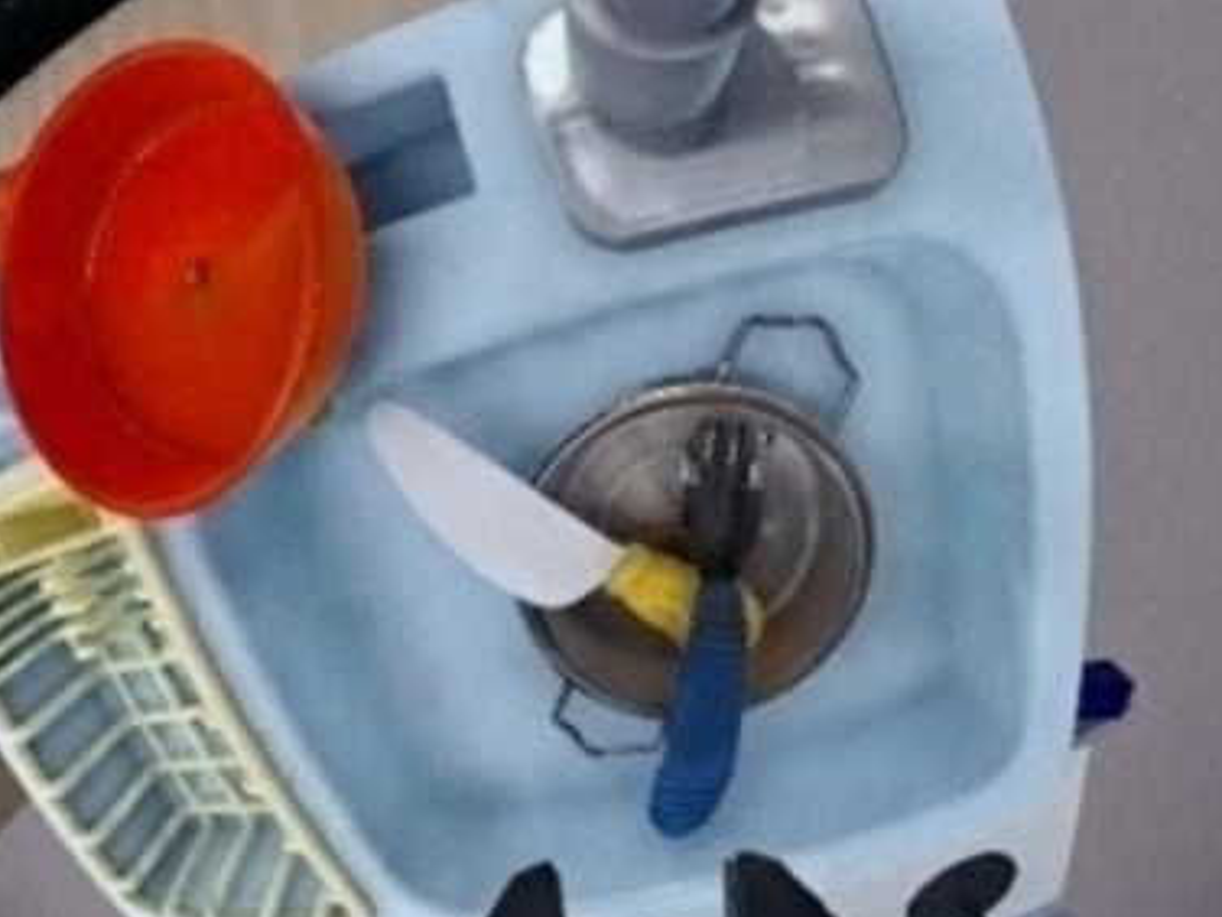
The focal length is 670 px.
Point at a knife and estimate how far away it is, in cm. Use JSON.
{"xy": [469, 521], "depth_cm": 16.2}
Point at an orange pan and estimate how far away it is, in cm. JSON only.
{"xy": [160, 255], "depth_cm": 12.1}
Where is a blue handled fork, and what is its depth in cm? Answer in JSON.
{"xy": [719, 642], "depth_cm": 17.3}
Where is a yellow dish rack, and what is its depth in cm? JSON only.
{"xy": [53, 525], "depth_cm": 16.4}
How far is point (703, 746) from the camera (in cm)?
17.3
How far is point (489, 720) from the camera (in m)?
0.22
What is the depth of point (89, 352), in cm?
12.5
